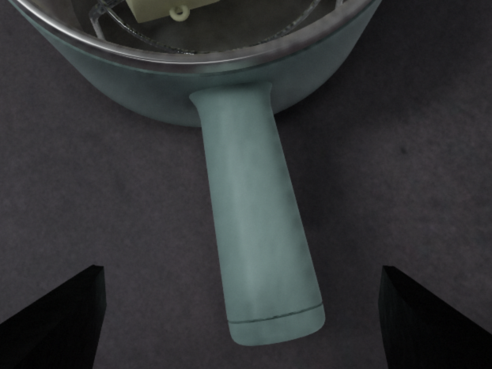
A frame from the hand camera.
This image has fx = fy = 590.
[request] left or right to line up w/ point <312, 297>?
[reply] Right.
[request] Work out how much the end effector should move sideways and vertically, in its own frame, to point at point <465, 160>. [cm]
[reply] Right: 9.6 centimetres, then down: 2.3 centimetres.
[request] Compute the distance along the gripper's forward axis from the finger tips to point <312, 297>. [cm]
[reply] 4.5 centimetres.
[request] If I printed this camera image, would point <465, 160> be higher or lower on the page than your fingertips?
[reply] Higher.
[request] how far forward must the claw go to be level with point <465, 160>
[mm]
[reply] 127 millimetres.
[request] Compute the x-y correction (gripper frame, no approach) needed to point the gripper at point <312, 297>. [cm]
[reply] Right: 2.1 centimetres, then down: 3.5 centimetres.
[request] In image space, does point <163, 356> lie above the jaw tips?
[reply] No.
